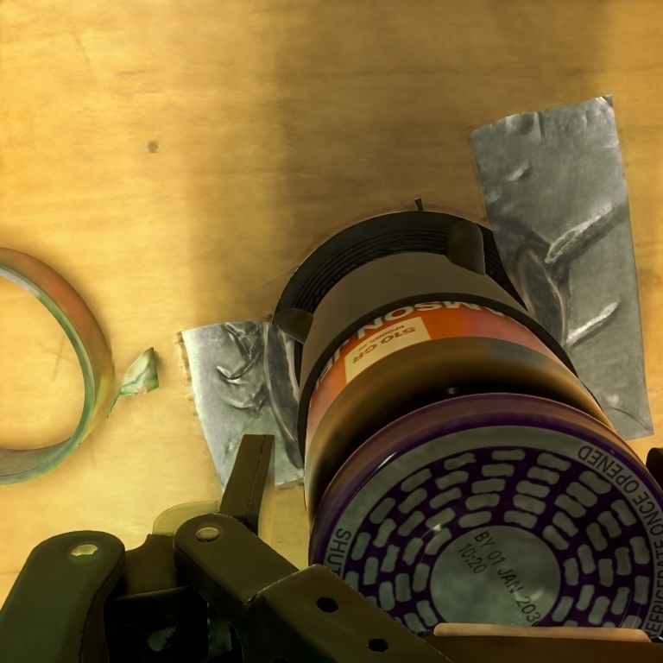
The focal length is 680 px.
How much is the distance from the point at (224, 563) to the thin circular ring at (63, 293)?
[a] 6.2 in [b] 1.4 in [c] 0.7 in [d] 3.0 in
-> [a] 6.2 in
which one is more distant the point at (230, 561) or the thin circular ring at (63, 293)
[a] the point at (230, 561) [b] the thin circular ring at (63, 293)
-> [b] the thin circular ring at (63, 293)
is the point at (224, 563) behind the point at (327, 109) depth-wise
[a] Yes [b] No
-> [b] No
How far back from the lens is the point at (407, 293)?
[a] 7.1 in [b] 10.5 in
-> [a] 7.1 in
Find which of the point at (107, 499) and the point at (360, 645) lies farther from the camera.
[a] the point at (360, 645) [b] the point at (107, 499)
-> [b] the point at (107, 499)
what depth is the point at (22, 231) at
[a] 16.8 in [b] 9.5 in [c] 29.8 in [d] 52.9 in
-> [b] 9.5 in
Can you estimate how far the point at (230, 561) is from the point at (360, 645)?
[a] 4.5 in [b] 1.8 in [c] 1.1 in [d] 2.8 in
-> [c] 1.1 in
